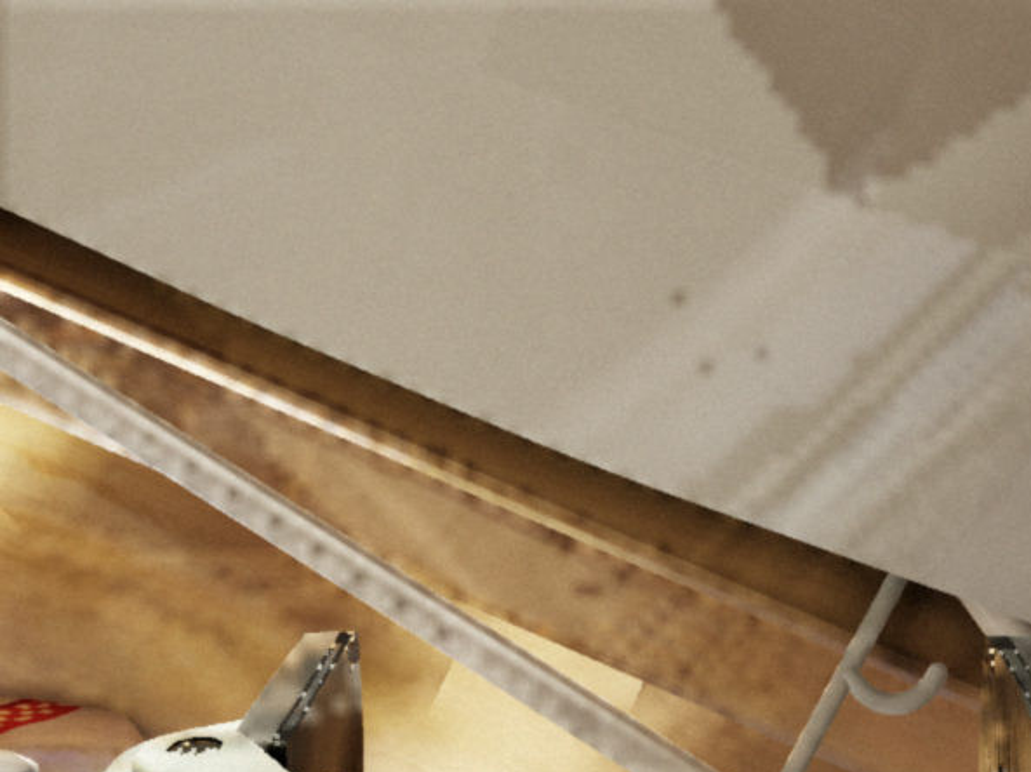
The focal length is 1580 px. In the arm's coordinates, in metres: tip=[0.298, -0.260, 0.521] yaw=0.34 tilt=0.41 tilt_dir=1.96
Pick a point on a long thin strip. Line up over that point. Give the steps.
Long thin strip: pixel (272, 508)
Where the gripper would land: (697, 756)
Offset right in the picture ≈ -0.065 m
Offset up in the picture ≈ 0.032 m
Picture right, in the arm's axes = (cos(yaw), sin(yaw)) = (cos(0.34), sin(0.34)) = (0.943, 0.333)
Picture up, in the arm's axes = (-sin(yaw), cos(yaw)) = (-0.333, 0.943)
Move = offset right × picture right + offset up × picture up = -0.065 × (0.943, 0.333) + 0.032 × (-0.333, 0.943) = (-0.072, 0.009) m
Goal = tip + move = (0.298, -0.260) + (-0.072, 0.009) = (0.226, -0.251) m
Length of the move = √((-0.072)² + 0.009²) = 0.073 m
Lined up already (within 0.02 m)? 0.073 ≥ 0.02, so no
